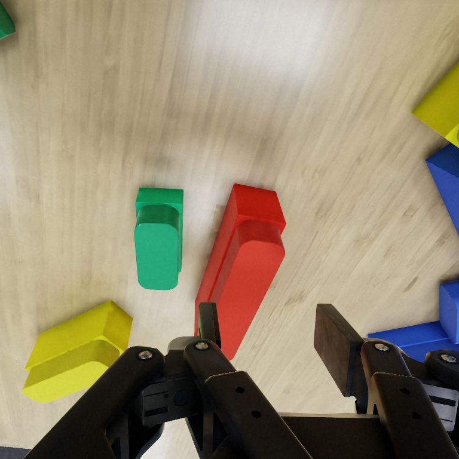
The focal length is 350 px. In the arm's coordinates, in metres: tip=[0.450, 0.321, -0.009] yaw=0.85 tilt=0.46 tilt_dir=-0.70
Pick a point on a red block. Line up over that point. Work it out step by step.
Red block: pixel (235, 265)
Going straight down, the gripper lands at: (252, 250)
Offset right in the image: about -0.009 m
Offset up in the image: about -0.011 m
Image right, in the arm's axes = (cos(yaw), sin(yaw)) = (cos(0.85), sin(0.85)) = (0.660, 0.751)
Image up, in the arm's axes = (-sin(yaw), cos(yaw)) = (-0.751, 0.660)
Move = offset right * image right + offset up * image up = -0.009 * (0.660, 0.751) + (-0.011) * (-0.751, 0.660) = (0.002, -0.014) m
New position = tip + move = (0.450, 0.321) + (0.002, -0.014) = (0.452, 0.307) m
Length of the move = sqrt(0.002^2 + (-0.014)^2) = 0.014 m
Lined up before moving (within 0.02 m)? 0.014 < 0.02, so yes
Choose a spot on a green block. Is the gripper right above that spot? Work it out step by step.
Green block: pixel (156, 227)
Going straight down, the gripper lands at: (252, 250)
Offset right in the image: about -0.057 m
Offset up in the image: about 0.001 m
Image right, in the arm's axes = (cos(yaw), sin(yaw)) = (cos(0.85), sin(0.85)) = (0.660, 0.751)
Image up, in the arm's axes = (-sin(yaw), cos(yaw)) = (-0.751, 0.660)
Move = offset right * image right + offset up * image up = -0.057 * (0.660, 0.751) + 0.001 * (-0.751, 0.660) = (-0.038, -0.042) m
New position = tip + move = (0.450, 0.321) + (-0.038, -0.042) = (0.412, 0.279) m
Length of the move = sqrt((-0.038)^2 + (-0.042)^2) = 0.057 m
Lined up (within 0.02 m)? 0.057 >= 0.02, so no
